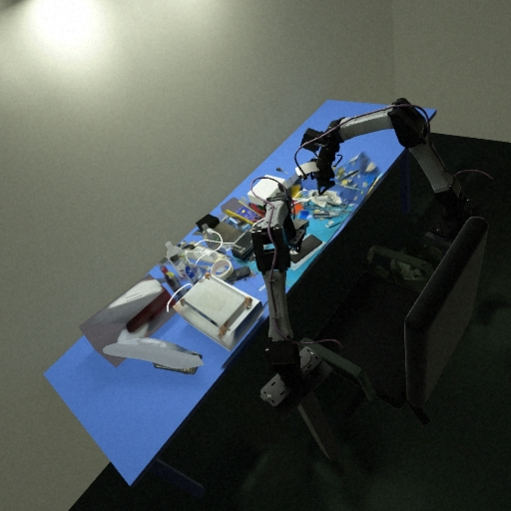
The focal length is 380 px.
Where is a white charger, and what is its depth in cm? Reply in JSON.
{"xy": [198, 252], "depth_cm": 157.3}
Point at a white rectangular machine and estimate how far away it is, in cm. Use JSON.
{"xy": [229, 303], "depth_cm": 128.3}
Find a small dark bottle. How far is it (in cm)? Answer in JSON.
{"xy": [170, 276], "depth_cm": 144.4}
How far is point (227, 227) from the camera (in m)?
1.696
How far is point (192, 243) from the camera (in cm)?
168.7
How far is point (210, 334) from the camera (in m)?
1.285
